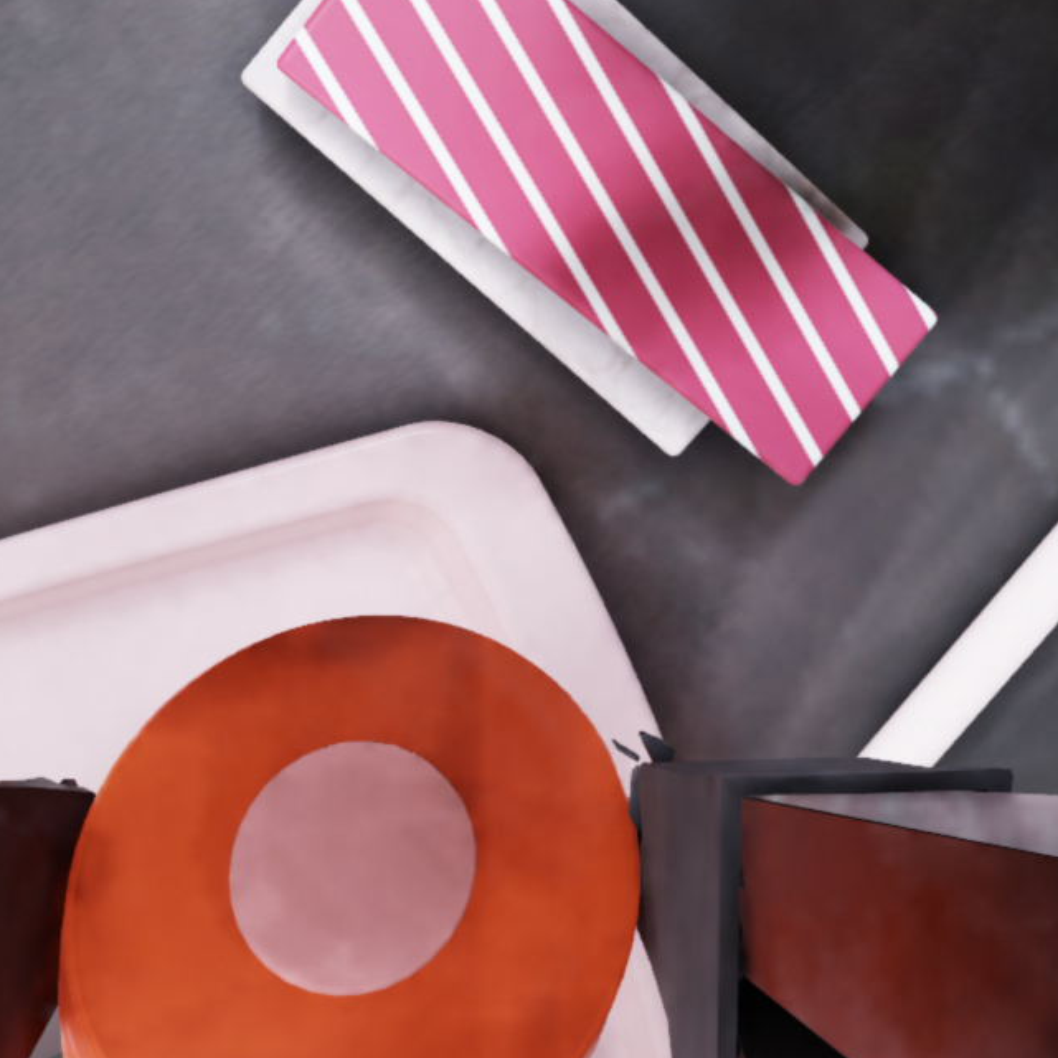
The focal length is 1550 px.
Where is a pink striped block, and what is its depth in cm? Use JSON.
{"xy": [557, 114], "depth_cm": 17.2}
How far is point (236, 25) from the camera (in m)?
0.20
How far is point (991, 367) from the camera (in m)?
0.21
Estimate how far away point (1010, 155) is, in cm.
20.5
